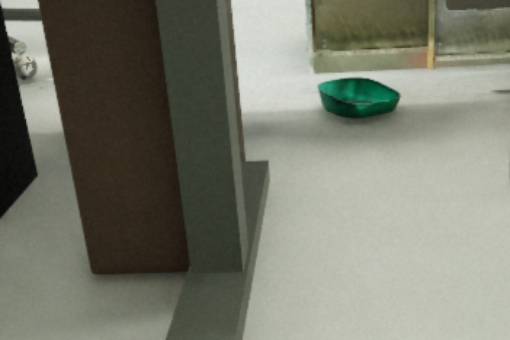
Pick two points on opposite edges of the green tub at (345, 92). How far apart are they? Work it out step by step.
Actual size ~ 15.3 cm
Opposite edges: (319, 98), (399, 98)
Size in pixels = 399 - 319 = 80 px
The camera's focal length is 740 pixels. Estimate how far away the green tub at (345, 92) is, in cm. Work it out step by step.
Distance = focal length * actual size / size in pixels = 740 * 15.3 / 80 = 141.5 cm
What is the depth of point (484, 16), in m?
1.65
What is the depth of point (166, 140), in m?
0.85
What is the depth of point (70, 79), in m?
0.82
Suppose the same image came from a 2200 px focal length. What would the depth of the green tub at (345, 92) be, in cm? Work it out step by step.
Distance = focal length * actual size / size in pixels = 2200 * 15.3 / 80 = 420.8 cm
